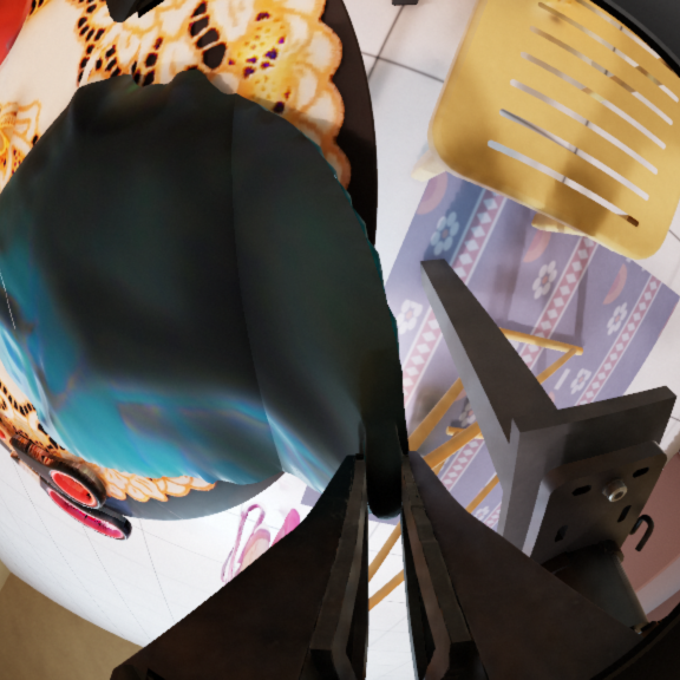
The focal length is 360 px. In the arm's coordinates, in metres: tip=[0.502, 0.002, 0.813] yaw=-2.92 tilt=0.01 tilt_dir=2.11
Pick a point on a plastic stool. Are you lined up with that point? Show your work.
Plastic stool: pixel (478, 79)
Where the gripper would land: (376, 212)
Error right in the picture ≈ 0.103 m
Error up in the picture ≈ 0.186 m
Picture right, in the arm's axes = (cos(yaw), sin(yaw)) = (cos(-2.92), sin(-2.92)) = (-0.976, -0.220)
Picture up, in the arm's axes = (-sin(yaw), cos(yaw)) = (0.220, -0.976)
Move = error right * picture right + error up * picture up = 0.103 * (-0.976, -0.220) + 0.186 * (0.220, -0.976) = (-0.060, -0.204) m
Target = tip + move = (0.502, 0.002) + (-0.060, -0.204) = (0.442, -0.202) m
Length of the move = sqrt((-0.060)^2 + (-0.204)^2) = 0.213 m
Lined up (within 0.02 m)? 0.213 >= 0.02, so no
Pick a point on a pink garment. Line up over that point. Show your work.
Pink garment: pixel (250, 550)
Where the gripper would land: (376, 212)
Error right in the picture ≈ -0.165 m
Error up in the picture ≈ -0.322 m
Picture right, in the arm's axes = (cos(yaw), sin(yaw)) = (cos(-2.92), sin(-2.92)) = (-0.976, -0.220)
Picture up, in the arm's axes = (-sin(yaw), cos(yaw)) = (0.220, -0.976)
Move = error right * picture right + error up * picture up = -0.165 * (-0.976, -0.220) + (-0.322) * (0.220, -0.976) = (0.090, 0.351) m
Target = tip + move = (0.502, 0.002) + (0.090, 0.351) = (0.592, 0.353) m
Length of the move = sqrt(0.090^2 + 0.351^2) = 0.362 m
Lined up before moving (within 0.02 m)? 0.362 >= 0.02, so no
